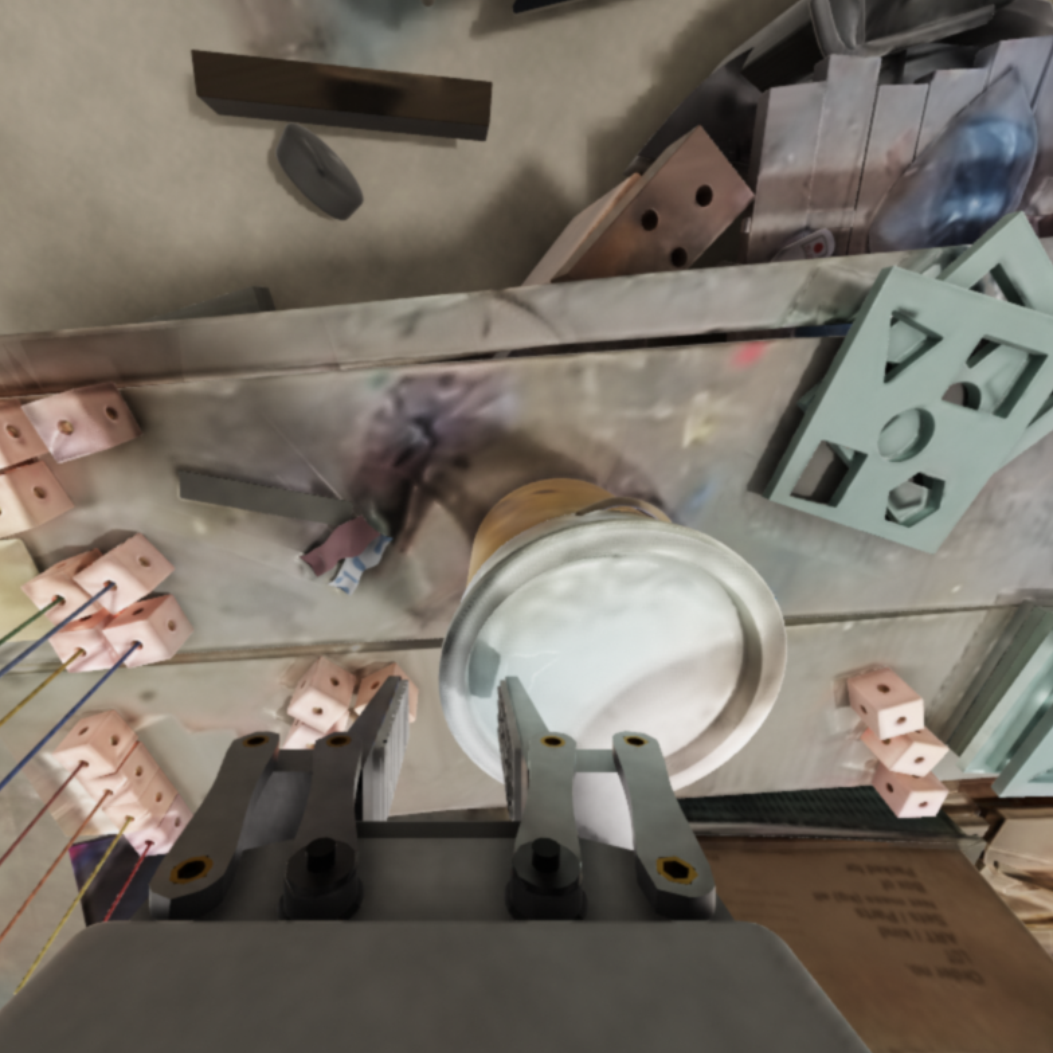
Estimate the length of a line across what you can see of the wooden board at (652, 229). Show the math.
Real span ≈ 9.8 cm
Edges: (621, 200), (690, 265)
Apparent span = √((690 - 621)² + (265 - 200)²) = 95 px
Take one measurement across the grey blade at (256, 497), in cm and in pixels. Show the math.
Real span ≈ 9.8 cm
Edges: (180, 484), (351, 515)
Apparent span = √((351 - 180)² + (515 - 484)²) = 174 px
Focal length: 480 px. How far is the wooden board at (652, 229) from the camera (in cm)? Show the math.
Depth = focal length × real span / apparent span = 480 × 9.8 / 95 = 49.5 cm
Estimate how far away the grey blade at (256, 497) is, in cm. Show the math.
Depth = focal length × real span / apparent span = 480 × 9.8 / 174 = 27.0 cm
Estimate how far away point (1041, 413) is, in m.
0.266
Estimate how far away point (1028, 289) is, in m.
0.238
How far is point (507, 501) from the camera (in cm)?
26.8
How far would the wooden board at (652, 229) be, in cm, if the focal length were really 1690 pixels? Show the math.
Depth = focal length × real span / apparent span = 1690 × 9.8 / 95 = 174.3 cm
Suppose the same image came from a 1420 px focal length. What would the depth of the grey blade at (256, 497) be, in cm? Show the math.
Depth = focal length × real span / apparent span = 1420 × 9.8 / 174 = 80.0 cm
